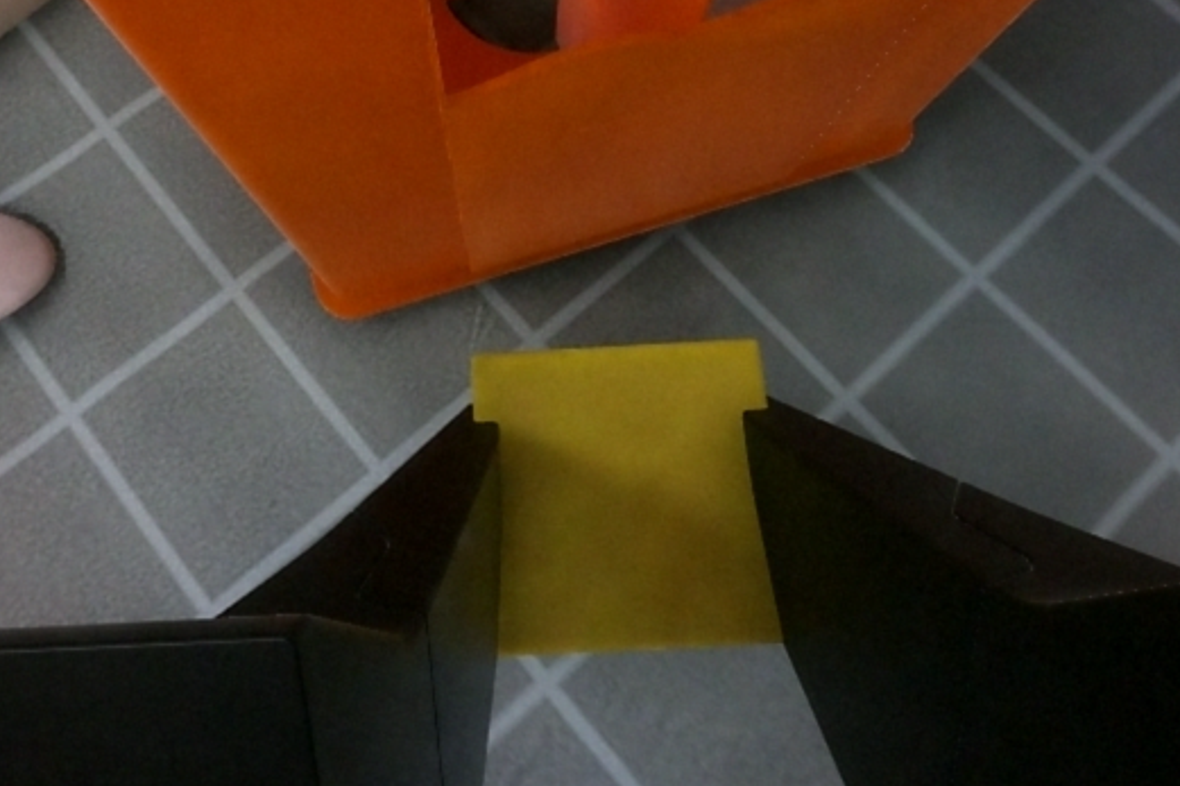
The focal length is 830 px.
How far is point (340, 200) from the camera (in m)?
0.118
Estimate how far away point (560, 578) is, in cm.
9.2
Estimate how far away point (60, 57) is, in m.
0.185
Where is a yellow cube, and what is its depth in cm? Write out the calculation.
Pixel: (583, 537)
Endpoints: (617, 346), (636, 649)
Size in pixels = √((636 − 617)² + (649 − 346)²) = 304 px
Actual size ≈ 3.3 cm
Distance = focal length × actual size / size in pixels = 830 × 3.3 / 304 = 9.0 cm
